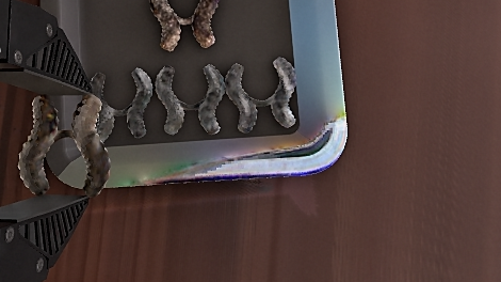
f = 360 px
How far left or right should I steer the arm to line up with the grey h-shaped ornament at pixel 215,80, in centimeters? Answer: Looks like 8.0 cm right.
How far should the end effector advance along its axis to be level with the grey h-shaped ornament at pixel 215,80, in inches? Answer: I'd say 2.0 in.
